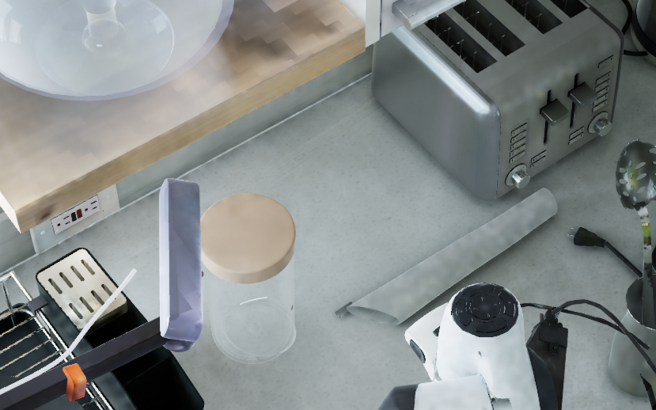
Given 4.4 ft, is point (457, 27) nearer the camera than that?
Options: No | Yes
No
Tell me the distance from the camera to the silver toaster at (500, 62).
Options: 10 ft | 7 ft
7 ft
Which sits closer to the camera, point (324, 66) or the black power cord at (584, 238), in this frame?
Options: the black power cord at (584, 238) | point (324, 66)
point (324, 66)
